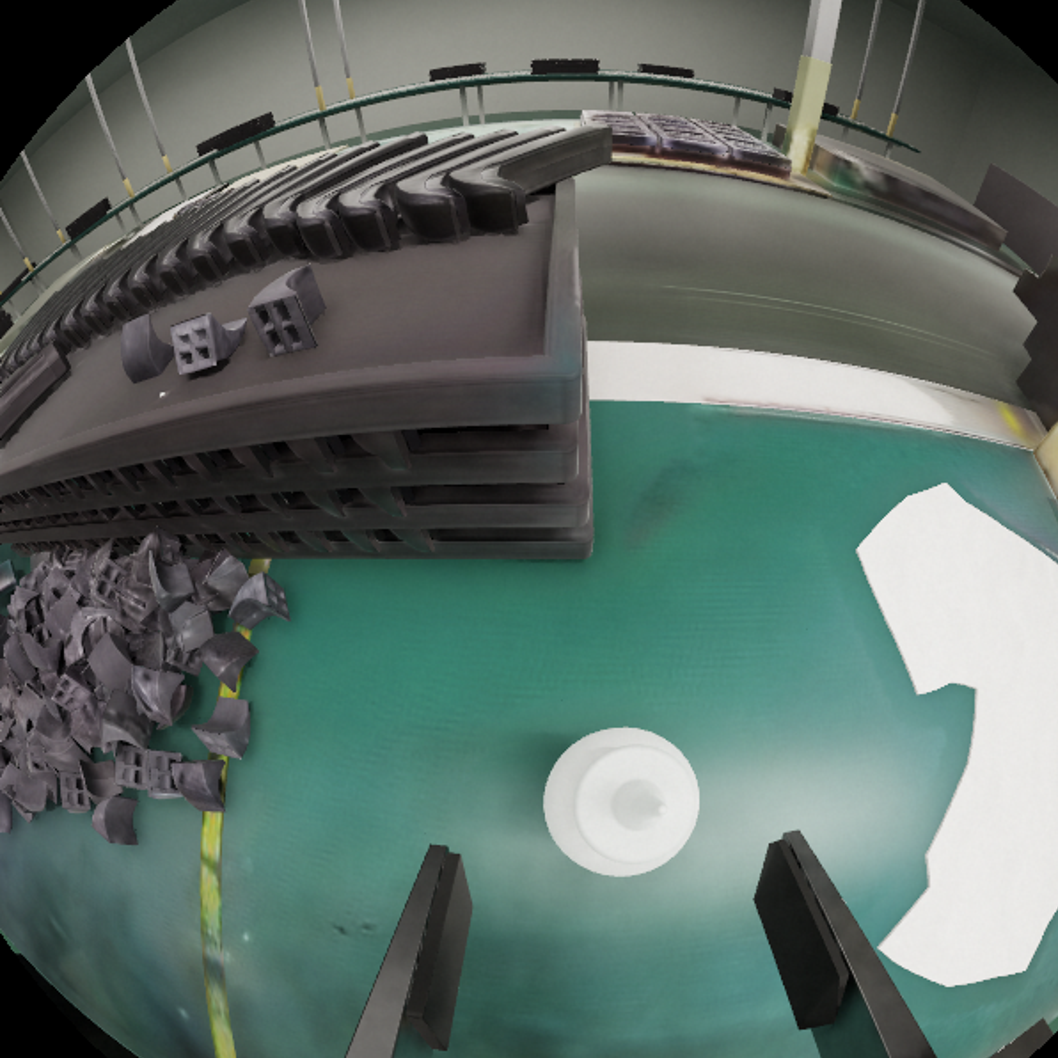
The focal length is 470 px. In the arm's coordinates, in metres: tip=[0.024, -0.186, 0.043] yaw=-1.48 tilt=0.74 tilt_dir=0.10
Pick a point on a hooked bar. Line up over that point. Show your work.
Hooked bar: pixel (181, 274)
Going straight down, the gripper lands at: (601, 851)
Error right in the picture ≈ -0.203 m
Error up in the picture ≈ 0.216 m
Picture right, in the arm's axes = (cos(yaw), sin(yaw)) = (cos(-1.48), sin(-1.48)) = (0.091, -0.996)
Picture up, in the arm's axes = (-sin(yaw), cos(yaw)) = (0.996, 0.091)
Move = error right × picture right + error up × picture up = -0.203 × (0.091, -0.996) + 0.216 × (0.996, 0.091) = (0.197, 0.222) m
Goal = tip + move = (0.024, -0.186) + (0.197, 0.222) = (0.221, 0.036) m
Length of the move = √(0.197² + 0.222²) = 0.297 m
Lined up already (within 0.02 m)? 0.297 ≥ 0.02, so no
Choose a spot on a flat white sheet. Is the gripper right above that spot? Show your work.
Flat white sheet: pixel (948, 561)
Going straight down, the gripper lands at: (601, 851)
Error right in the picture ≈ 0.188 m
Error up in the picture ≈ 0.112 m
Picture right, in the arm's axes = (cos(yaw), sin(yaw)) = (cos(-1.48), sin(-1.48)) = (0.091, -0.996)
Picture up, in the arm's axes = (-sin(yaw), cos(yaw)) = (0.996, 0.091)
Move = error right × picture right + error up × picture up = 0.188 × (0.091, -0.996) + 0.112 × (0.996, 0.091) = (0.129, -0.177) m
Goal = tip + move = (0.024, -0.186) + (0.129, -0.177) = (0.153, -0.363) m
Length of the move = √(0.129² + (-0.177)²) = 0.219 m
Lined up (within 0.02 m)? 0.219 ≥ 0.02, so no
